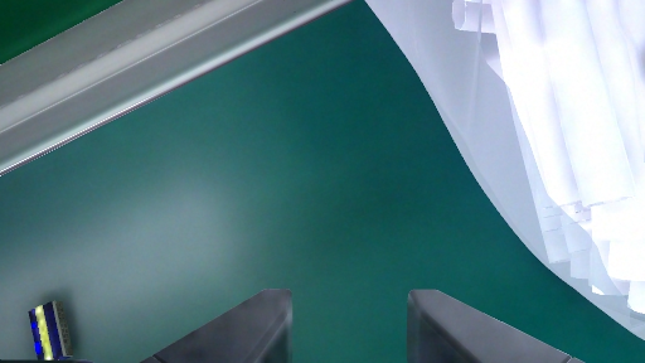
Operator: How far apart are the jaw tips and the loose connector housing? Tell me briefly.
Robot: I'd put it at 202 millimetres.
Operator: How far is the spot at pixel [33, 214] from my fingertips? Tell me briefly.
Robot: 225 millimetres.
Operator: Which of the spot at pixel [318, 226] and the spot at pixel [98, 172] has the smaller distance to the fingertips? Tell me briefly.
Robot: The answer is the spot at pixel [318, 226].
